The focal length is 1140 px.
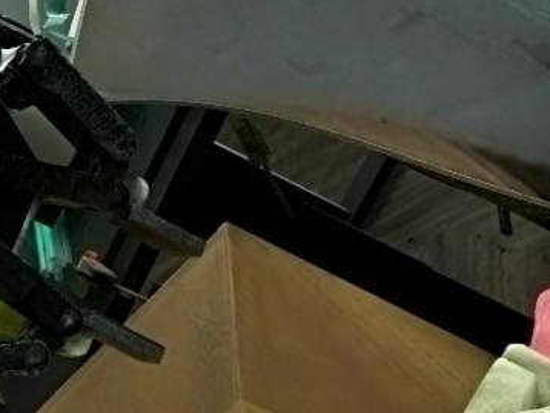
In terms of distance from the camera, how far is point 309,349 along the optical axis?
663mm

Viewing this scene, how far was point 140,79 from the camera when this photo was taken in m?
0.78

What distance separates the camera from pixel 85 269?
1.05 metres

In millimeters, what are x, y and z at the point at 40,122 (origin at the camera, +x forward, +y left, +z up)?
(1149, 239, 86)

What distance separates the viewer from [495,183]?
77.1cm

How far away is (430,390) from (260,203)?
1.632ft

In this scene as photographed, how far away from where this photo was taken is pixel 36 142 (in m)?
1.15

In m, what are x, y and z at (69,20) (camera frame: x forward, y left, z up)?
(1.605, 0.291, 0.264)

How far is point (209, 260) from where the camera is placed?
691 mm

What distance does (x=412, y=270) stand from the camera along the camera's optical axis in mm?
1284

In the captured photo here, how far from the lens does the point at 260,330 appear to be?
64.4cm

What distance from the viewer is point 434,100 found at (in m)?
0.82

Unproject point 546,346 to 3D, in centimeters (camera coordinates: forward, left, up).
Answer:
(67.9, -15.9, -8.2)
